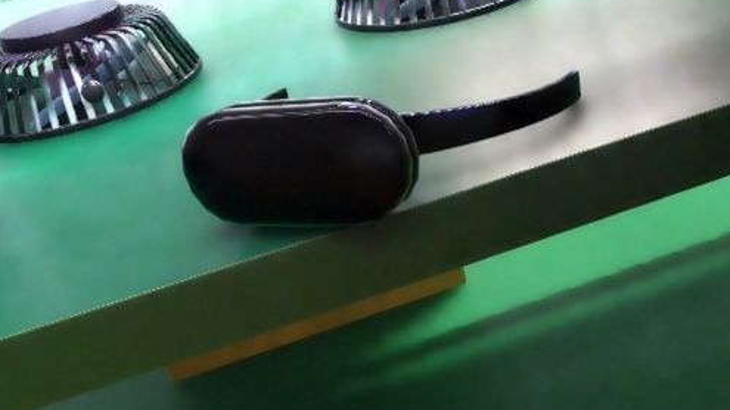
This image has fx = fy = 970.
1. Is the spot at x=339, y=279 nearer than 20 centimeters to the camera or not? Reply YES or NO.
NO
2. Depth reading at the spot at x=654, y=164? Use centimetres.
around 39.5 centimeters
3. Give me the depth of the spot at x=344, y=354. Use centimetres.
around 167.4 centimeters
4. Depth of the spot at x=559, y=61 from the viewer? Use centimetres.
around 49.1 centimeters
5. Tell me the distance between the camera and the spot at x=726, y=288. Use centimetres.
around 157.2 centimeters
6. When you look at this photo, can you tell me which of the two, the spot at x=536, y=342 or the spot at x=456, y=12, is positioned farther away from the camera that took it?
the spot at x=536, y=342
7. Give the 3D distance separating the spot at x=339, y=279 and the spot at x=559, y=61. Use centimetres.
around 18.6 centimeters
